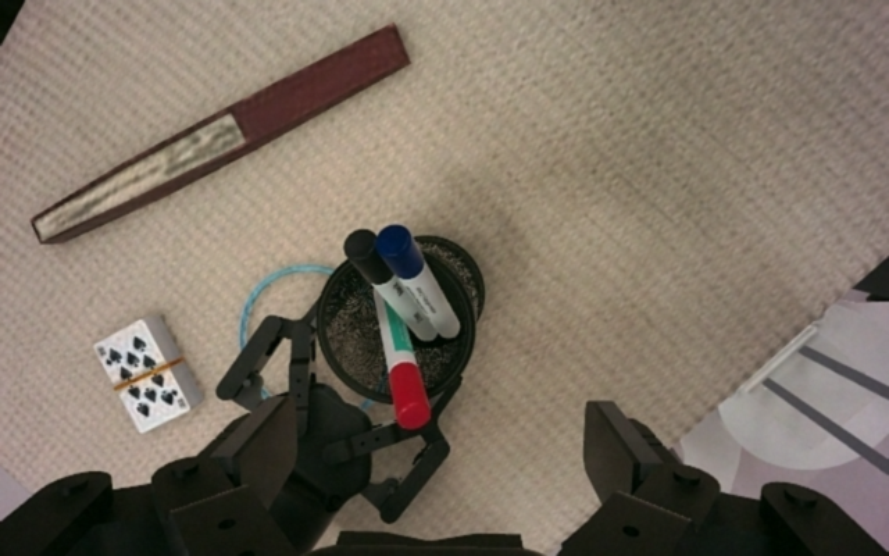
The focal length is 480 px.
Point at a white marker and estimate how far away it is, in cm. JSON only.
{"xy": [389, 327], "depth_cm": 29.7}
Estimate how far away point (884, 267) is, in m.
0.602
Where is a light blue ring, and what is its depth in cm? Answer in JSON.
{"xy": [263, 285], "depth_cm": 38.1}
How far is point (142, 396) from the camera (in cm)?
39.7
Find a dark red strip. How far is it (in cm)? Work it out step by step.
Pixel: (295, 93)
Edge pixels: (37, 236), (402, 43)
Apparent size = √((402 − 37)² + (236 − 43)²) = 413 px
Physical size ≈ 32.8 cm
Depth = focal length × physical size / apparent size = 480 × 32.8 / 413 = 38.1 cm
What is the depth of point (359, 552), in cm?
7.6
